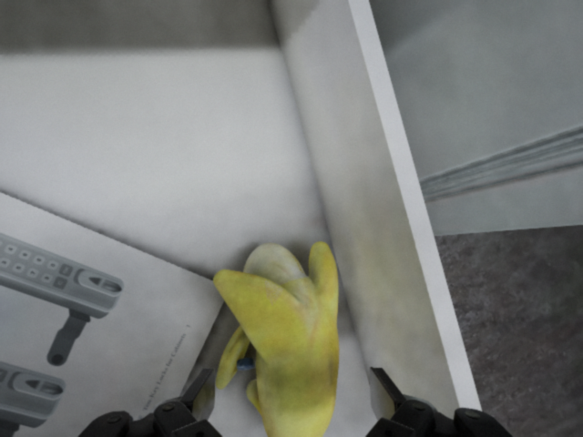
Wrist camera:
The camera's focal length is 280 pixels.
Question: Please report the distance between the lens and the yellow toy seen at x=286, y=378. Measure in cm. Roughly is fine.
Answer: 15

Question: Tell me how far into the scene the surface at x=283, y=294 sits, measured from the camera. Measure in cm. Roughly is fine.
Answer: 16

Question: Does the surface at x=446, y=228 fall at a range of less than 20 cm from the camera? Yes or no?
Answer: no

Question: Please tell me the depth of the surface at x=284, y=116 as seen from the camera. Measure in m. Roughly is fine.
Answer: 0.23

